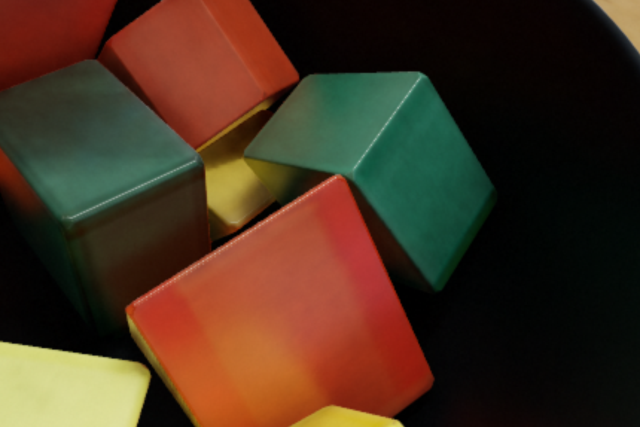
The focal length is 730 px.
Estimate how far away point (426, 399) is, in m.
0.136
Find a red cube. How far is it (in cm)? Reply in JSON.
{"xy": [237, 336], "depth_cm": 11.4}
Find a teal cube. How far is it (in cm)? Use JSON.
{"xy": [93, 179], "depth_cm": 12.6}
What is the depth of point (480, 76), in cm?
14.8
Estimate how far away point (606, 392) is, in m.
0.089
